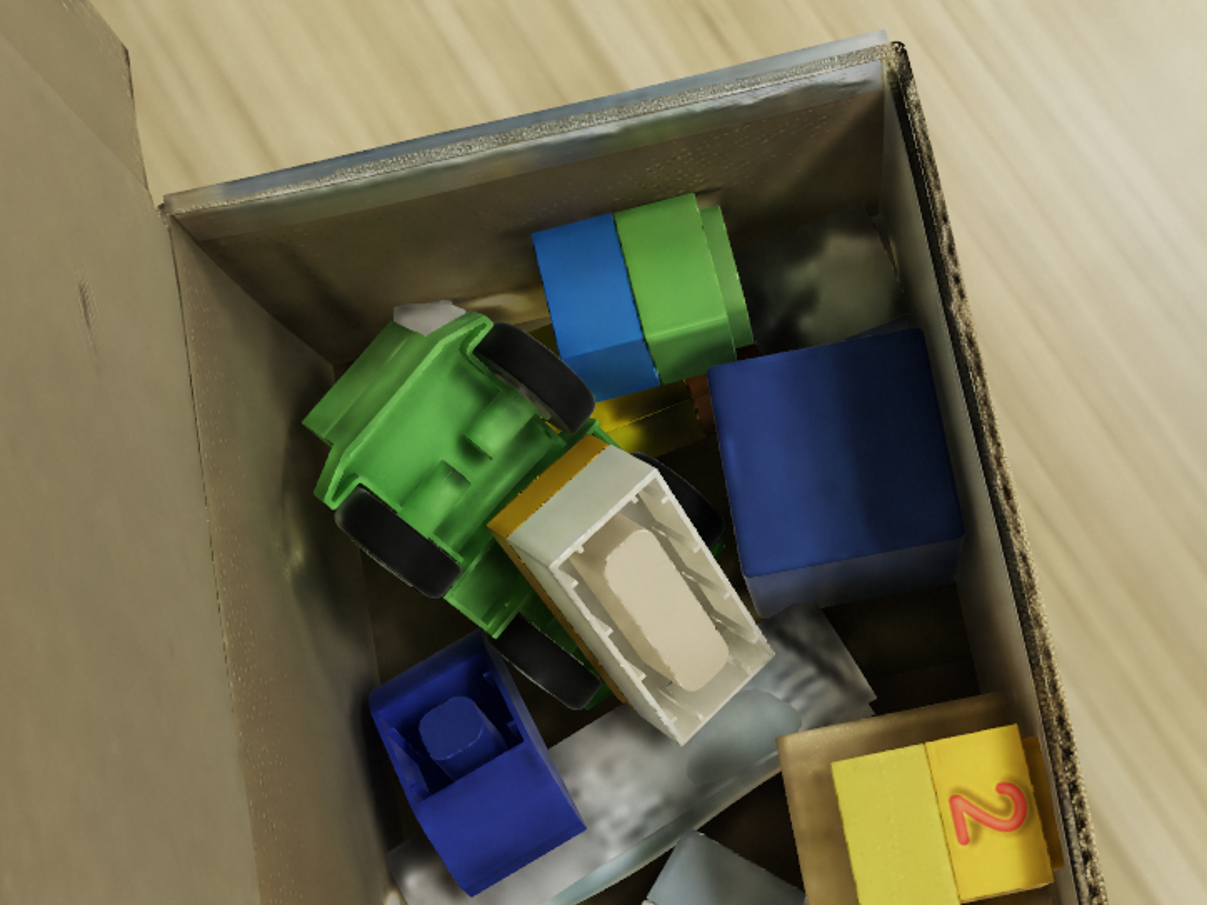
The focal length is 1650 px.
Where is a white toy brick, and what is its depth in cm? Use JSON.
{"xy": [582, 520], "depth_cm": 35.1}
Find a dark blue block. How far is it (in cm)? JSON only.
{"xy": [817, 477], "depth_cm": 37.3}
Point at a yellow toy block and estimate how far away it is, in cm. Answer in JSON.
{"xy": [912, 802], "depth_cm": 32.4}
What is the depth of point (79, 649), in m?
0.255
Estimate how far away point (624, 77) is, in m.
0.461
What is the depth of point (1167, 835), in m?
0.410
